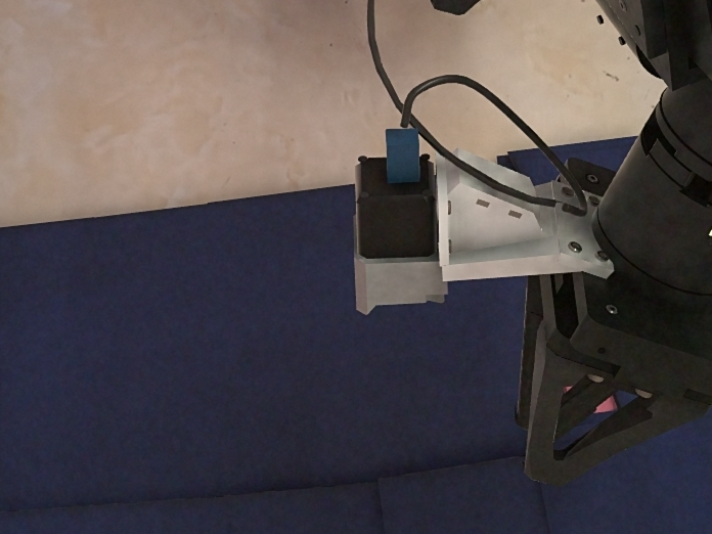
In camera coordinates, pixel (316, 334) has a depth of 41.2 inches.
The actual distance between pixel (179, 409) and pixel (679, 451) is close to 8.5 inches.
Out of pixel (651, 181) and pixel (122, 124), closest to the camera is pixel (651, 181).
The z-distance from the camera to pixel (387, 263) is 33.7 inches.
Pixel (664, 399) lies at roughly 34.1 inches from the camera.
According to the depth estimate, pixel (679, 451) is 38.8 inches from the camera.
